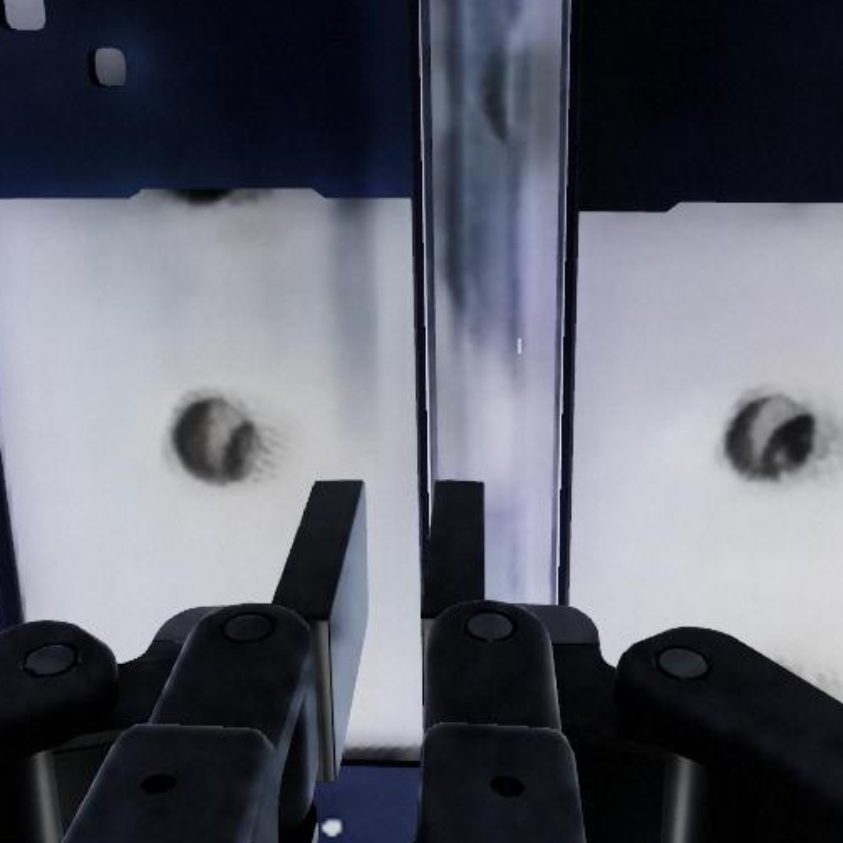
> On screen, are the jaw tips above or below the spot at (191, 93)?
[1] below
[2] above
1
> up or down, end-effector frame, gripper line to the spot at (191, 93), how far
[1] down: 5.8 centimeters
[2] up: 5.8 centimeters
2
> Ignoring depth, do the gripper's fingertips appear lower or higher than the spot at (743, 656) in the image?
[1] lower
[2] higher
2
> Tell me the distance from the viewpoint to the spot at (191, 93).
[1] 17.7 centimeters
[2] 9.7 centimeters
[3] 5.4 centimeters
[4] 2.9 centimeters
1
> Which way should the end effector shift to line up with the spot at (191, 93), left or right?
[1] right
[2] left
2
